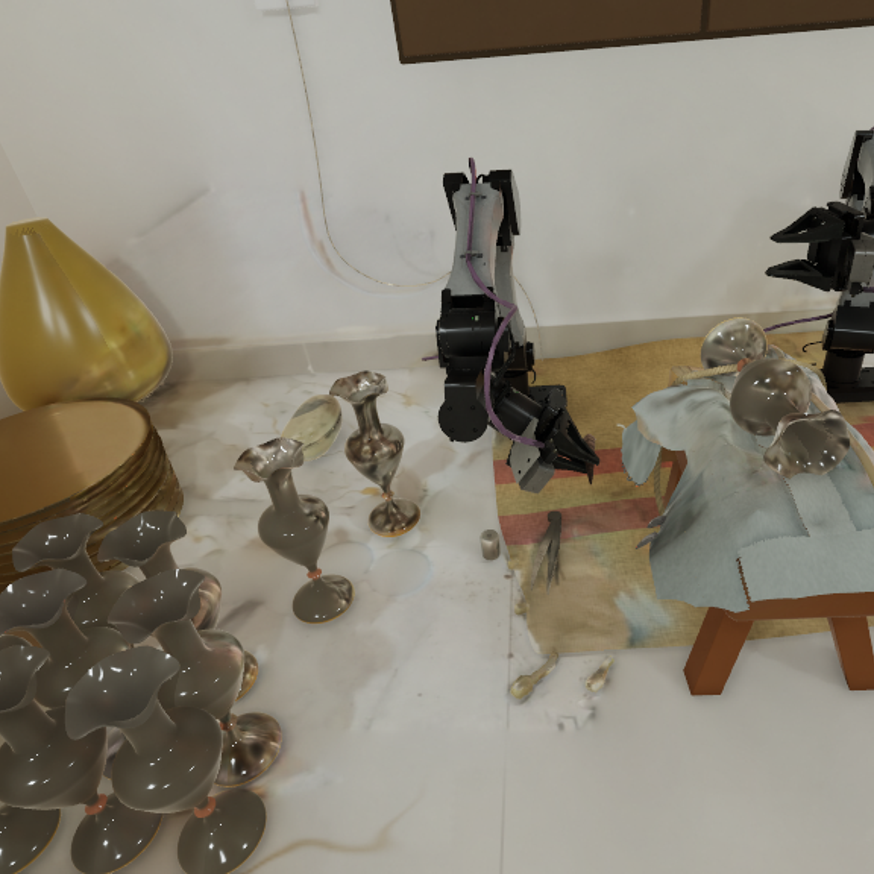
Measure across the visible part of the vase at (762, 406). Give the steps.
True size ≈ 8.5 cm
Edges: (740, 426), (803, 372)
Size in pixels = √((803 - 740)² + (426 - 372)²) = 83 px
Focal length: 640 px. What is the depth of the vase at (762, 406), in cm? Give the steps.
Distance from the camera = focal length × true size / size in pixels = 640 × 8.5 / 83 = 65.5 cm
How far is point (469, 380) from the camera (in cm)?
69.8
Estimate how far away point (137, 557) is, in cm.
66.3
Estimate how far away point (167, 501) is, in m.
1.025
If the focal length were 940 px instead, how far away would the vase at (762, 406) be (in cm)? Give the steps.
Distance from the camera = focal length × true size / size in pixels = 940 × 8.5 / 83 = 96.3 cm
